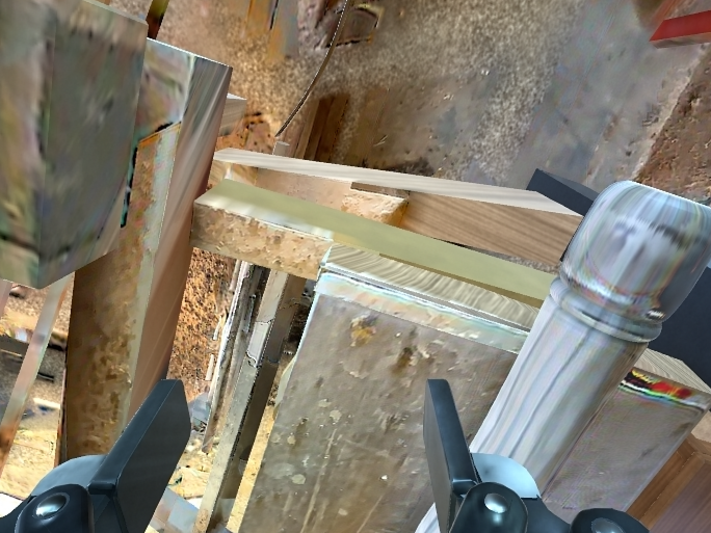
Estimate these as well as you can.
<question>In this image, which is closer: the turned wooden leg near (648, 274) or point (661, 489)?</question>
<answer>The turned wooden leg near (648, 274).</answer>
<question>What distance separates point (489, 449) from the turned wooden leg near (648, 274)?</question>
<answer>13.5cm.</answer>
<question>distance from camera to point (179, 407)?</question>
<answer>12.2cm.</answer>
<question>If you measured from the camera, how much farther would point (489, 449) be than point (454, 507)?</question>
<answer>16.5cm.</answer>
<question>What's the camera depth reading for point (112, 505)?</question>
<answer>9.1cm.</answer>
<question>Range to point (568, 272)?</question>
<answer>21.6cm.</answer>
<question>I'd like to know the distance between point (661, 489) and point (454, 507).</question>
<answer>95.5cm.</answer>
